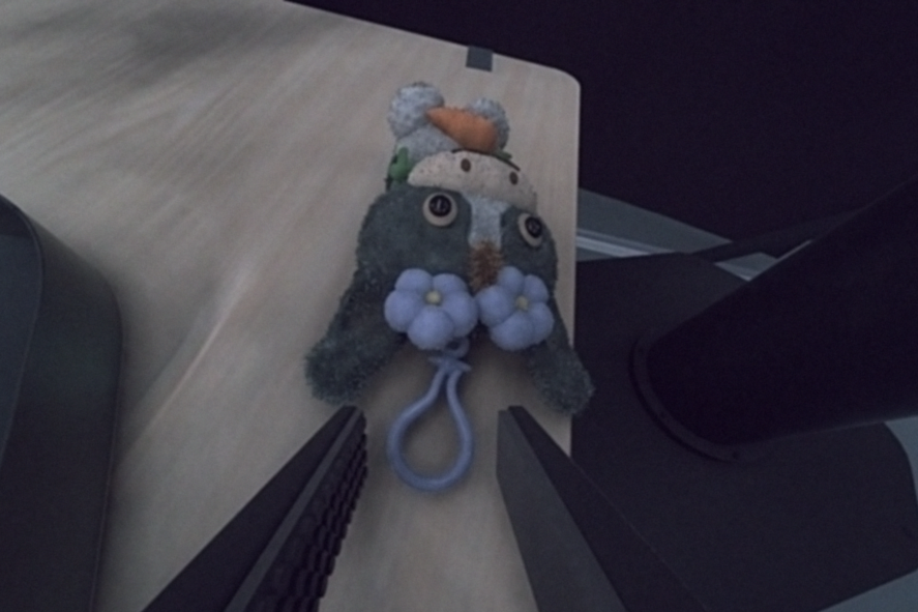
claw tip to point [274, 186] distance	0.15m
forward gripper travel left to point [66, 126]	0.09m
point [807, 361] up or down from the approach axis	down
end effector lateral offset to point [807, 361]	0.30m to the right
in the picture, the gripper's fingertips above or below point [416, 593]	above
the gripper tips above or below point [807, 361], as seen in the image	below
